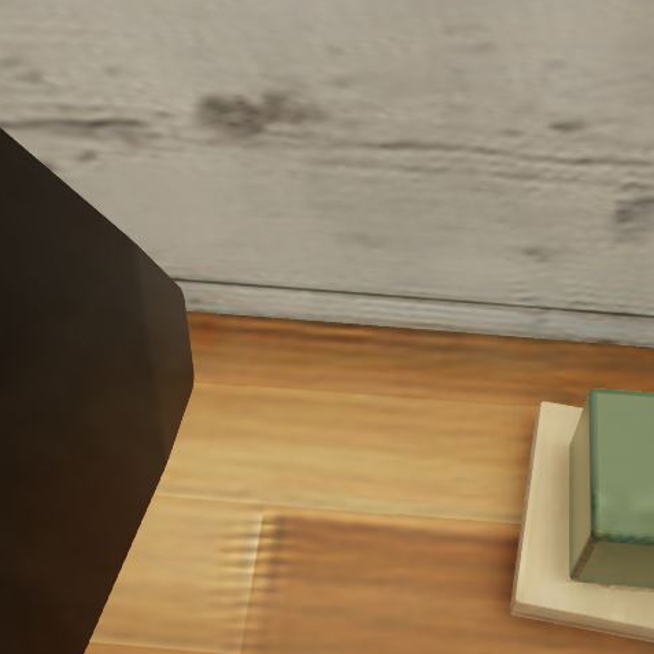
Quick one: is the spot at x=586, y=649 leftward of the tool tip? No.
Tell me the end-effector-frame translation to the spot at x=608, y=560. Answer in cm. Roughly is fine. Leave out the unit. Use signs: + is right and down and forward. [3, 8, 4]
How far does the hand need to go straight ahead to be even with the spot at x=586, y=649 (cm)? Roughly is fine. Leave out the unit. 5
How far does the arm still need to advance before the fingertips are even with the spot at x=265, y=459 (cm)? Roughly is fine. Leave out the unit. 9
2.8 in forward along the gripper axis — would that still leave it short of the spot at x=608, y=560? No.
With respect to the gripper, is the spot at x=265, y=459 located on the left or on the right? left
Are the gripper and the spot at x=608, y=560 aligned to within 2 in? No.
